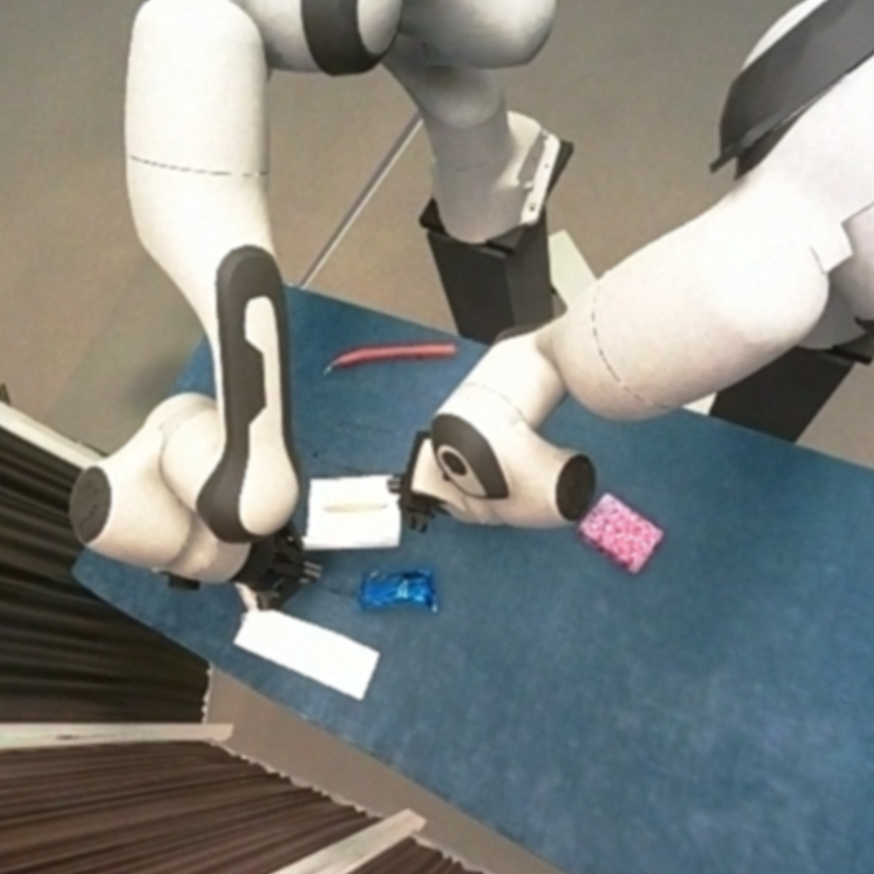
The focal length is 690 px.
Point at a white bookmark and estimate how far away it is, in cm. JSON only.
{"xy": [292, 644], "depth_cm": 97.7}
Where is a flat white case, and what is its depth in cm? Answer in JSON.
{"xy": [321, 533], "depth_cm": 101.7}
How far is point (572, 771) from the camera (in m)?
0.839
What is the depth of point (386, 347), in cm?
108.3
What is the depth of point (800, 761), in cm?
78.1
